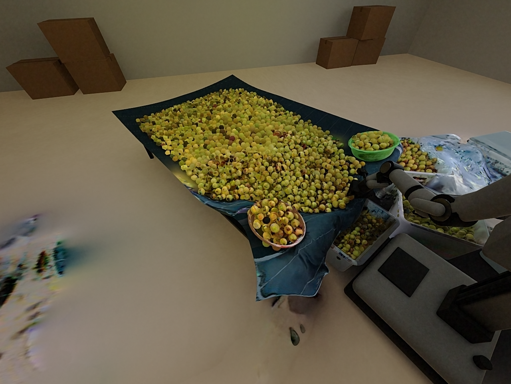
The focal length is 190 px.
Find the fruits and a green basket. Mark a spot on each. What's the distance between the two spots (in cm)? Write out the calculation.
Fruits: pixel (281, 220), depth ≈ 73.3 cm
Green basket: pixel (377, 155), depth ≈ 111.6 cm
Offset in the image plane ≈ 69.4 cm
Depth offset = 111.6 - 73.3 = 38.3 cm
Total distance = √(offset in the image plane² + depth offset²) = √(69.4² + 38.3²) = 79.3 cm
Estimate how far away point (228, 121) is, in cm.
127.4
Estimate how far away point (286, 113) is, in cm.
156.9
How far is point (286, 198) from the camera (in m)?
0.942
